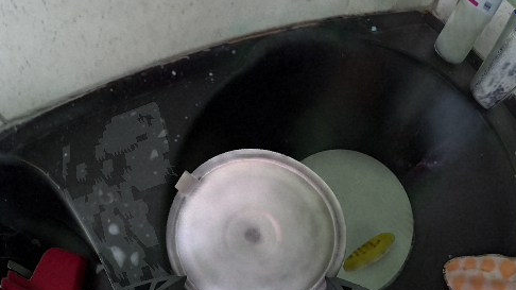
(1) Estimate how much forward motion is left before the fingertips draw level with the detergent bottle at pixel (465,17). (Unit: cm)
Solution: 14.1
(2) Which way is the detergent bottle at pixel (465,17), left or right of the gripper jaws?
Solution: right
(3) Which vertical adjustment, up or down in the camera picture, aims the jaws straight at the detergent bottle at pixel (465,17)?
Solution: up
